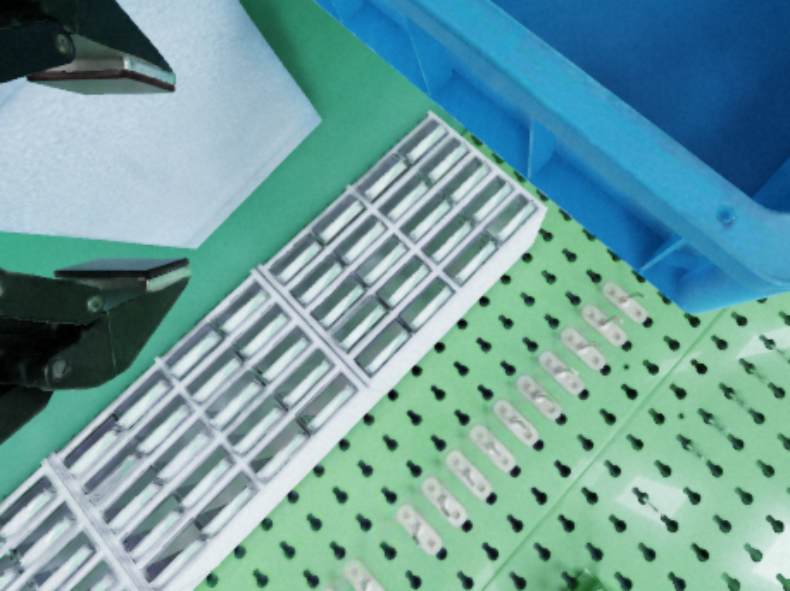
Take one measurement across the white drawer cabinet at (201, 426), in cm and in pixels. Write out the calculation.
True size ≈ 24.0 cm
Edges: (148, 369), (274, 506)
Size in the image = √((274 - 148)² + (506 - 369)²) = 186 px
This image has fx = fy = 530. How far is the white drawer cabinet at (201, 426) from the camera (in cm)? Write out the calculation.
Depth = focal length × true size / size in the image = 530 × 24.0 / 186 = 68.4 cm
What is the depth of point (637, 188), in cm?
19.3
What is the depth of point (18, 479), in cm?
64.1
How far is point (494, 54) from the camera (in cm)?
20.6
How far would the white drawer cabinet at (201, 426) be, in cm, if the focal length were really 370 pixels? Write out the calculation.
Depth = focal length × true size / size in the image = 370 × 24.0 / 186 = 47.7 cm
